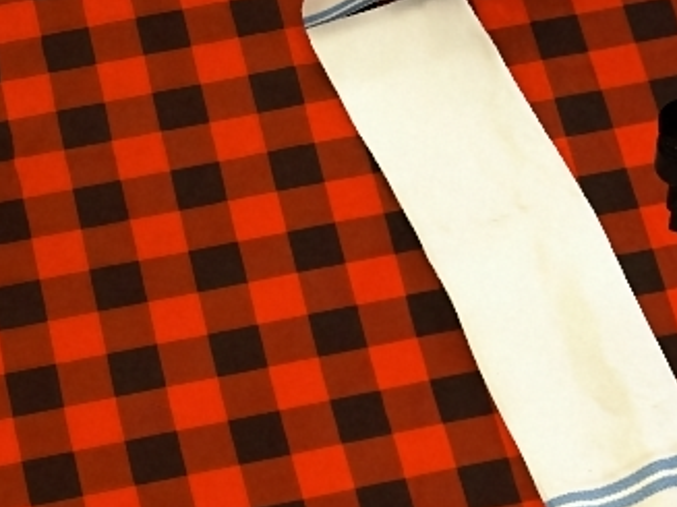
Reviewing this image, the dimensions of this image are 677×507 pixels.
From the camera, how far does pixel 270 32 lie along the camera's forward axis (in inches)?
96.95

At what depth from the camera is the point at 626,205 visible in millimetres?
2356

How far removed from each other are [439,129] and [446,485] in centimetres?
33.1

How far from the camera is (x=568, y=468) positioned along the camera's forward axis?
2220mm

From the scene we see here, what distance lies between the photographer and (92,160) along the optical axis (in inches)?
94.30

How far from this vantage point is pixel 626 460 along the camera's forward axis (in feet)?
7.282

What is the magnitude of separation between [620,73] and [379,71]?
20.0cm

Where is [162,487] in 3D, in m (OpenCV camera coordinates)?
(-0.135, 0.179, 2.226)

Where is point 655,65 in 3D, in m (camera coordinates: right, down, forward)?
(0.264, -0.157, 2.433)

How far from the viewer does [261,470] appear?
2232mm

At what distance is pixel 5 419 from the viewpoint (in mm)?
2263

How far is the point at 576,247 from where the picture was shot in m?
2.325
